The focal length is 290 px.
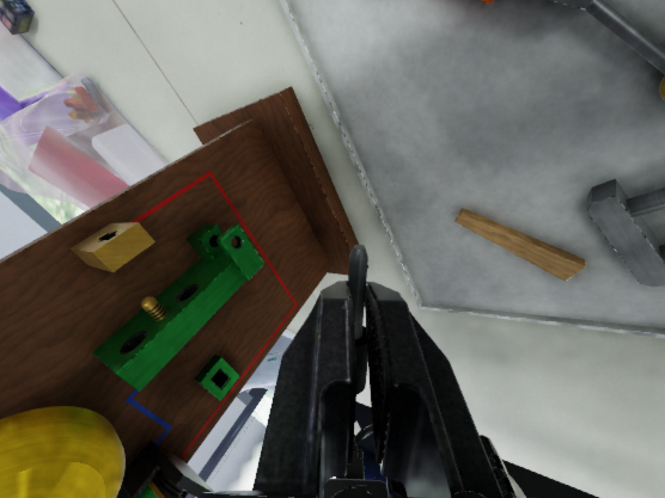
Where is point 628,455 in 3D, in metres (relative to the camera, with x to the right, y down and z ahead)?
(0.301, 0.209, 0.301)

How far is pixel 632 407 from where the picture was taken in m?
0.256

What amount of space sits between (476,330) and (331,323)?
27.4 centimetres

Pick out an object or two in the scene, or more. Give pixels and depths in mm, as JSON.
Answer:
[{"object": "wedge", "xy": [553, 258], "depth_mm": 188}, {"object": "red box", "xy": [75, 121], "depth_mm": 325}, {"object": "magnet", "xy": [646, 249], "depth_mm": 149}]

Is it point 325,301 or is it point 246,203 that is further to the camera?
point 246,203

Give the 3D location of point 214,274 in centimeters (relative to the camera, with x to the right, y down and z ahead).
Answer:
(-7.0, 1.4, 17.8)

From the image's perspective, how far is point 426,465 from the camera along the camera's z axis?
5.0 centimetres

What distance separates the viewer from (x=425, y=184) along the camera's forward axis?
20.8cm

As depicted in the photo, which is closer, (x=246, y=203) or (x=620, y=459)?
(x=246, y=203)

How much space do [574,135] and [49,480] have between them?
0.274 m

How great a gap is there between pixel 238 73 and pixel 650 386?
1.343 ft

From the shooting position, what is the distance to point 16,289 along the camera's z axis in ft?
0.452

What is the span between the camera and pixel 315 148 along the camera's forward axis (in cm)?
23.7

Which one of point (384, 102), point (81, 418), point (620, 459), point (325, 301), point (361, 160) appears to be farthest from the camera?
point (620, 459)

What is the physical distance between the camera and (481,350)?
0.310 metres

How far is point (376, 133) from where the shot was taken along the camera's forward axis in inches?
7.92

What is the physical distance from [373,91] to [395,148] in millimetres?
40

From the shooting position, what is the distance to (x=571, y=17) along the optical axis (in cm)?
12.0
